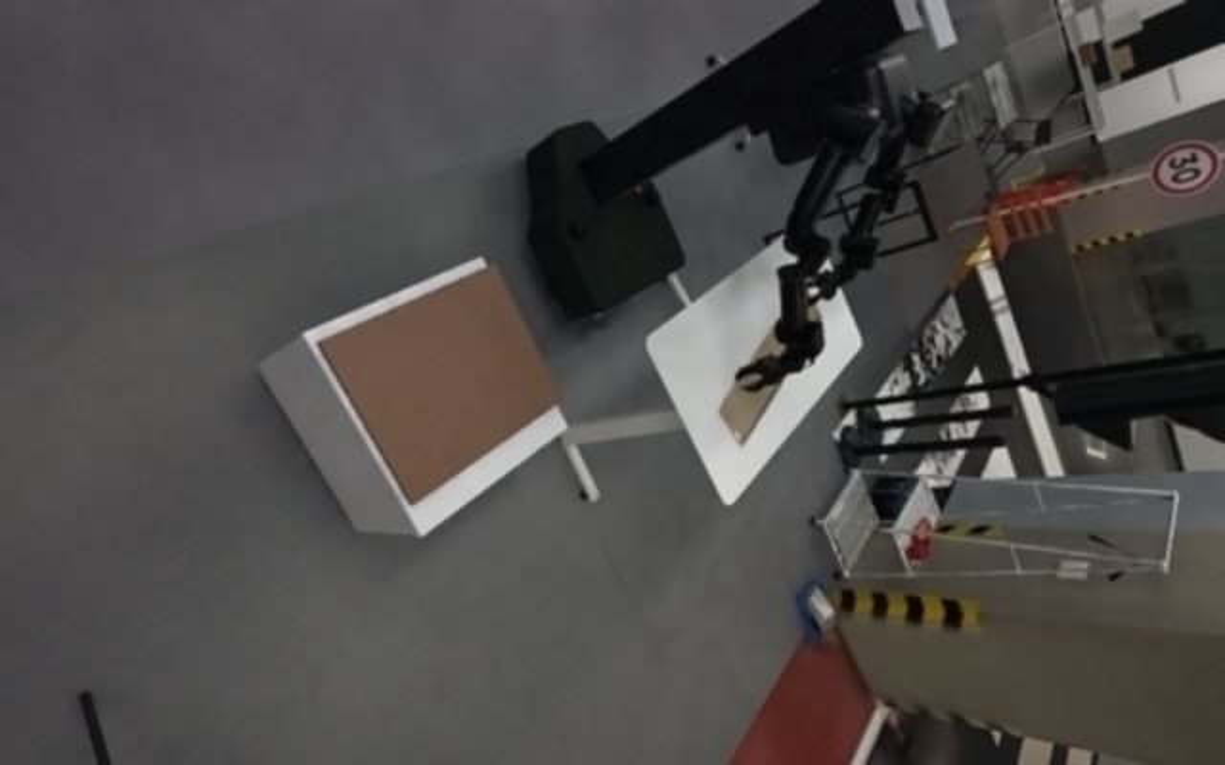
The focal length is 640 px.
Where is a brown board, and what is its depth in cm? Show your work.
Position in the image: (425, 429)
Opposite edges: (405, 304), (482, 456)
Span in pixels = sqrt((482 - 405)^2 + (456 - 304)^2) = 170 px
True span: about 46.7 cm
Depth = focal length * true span / span in pixels = 640 * 46.7 / 170 = 175.8 cm
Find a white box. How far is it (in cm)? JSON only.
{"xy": [351, 480], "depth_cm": 182.2}
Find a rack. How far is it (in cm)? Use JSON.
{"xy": [904, 530], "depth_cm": 333.9}
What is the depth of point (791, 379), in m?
2.351
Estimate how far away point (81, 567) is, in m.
1.559
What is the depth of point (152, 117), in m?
1.803
